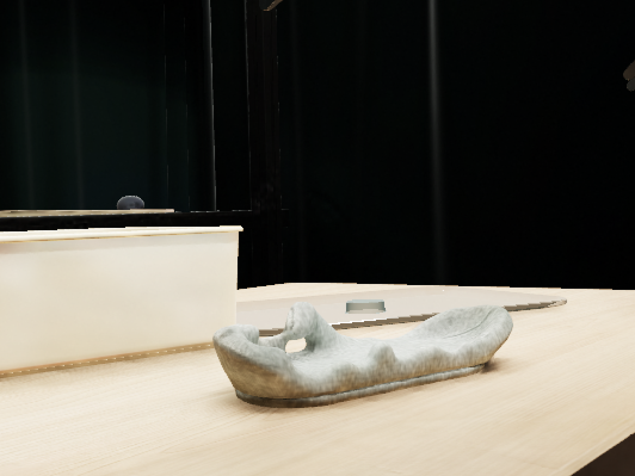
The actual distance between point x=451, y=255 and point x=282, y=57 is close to 0.6 metres.
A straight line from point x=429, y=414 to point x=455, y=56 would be 1.8 metres long.
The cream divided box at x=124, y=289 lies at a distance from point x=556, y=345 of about 0.3 metres.
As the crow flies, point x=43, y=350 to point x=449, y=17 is 1.7 metres.
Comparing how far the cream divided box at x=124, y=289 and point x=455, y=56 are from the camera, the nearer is the cream divided box at x=124, y=289.
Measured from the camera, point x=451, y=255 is 2.1 metres away.
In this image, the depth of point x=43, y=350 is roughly 0.5 metres.
